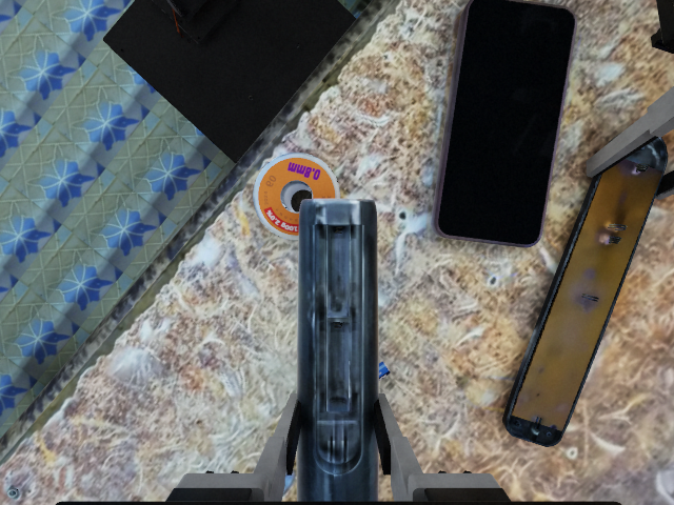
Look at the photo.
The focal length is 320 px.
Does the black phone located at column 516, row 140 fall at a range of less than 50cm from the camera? Yes.
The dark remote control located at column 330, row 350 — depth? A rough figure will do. Around 17cm.
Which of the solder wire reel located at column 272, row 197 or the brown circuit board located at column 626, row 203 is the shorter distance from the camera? The solder wire reel.
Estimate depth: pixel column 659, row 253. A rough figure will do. Around 24cm.
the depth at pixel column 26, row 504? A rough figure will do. Around 25cm.
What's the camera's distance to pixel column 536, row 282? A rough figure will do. Around 24cm.
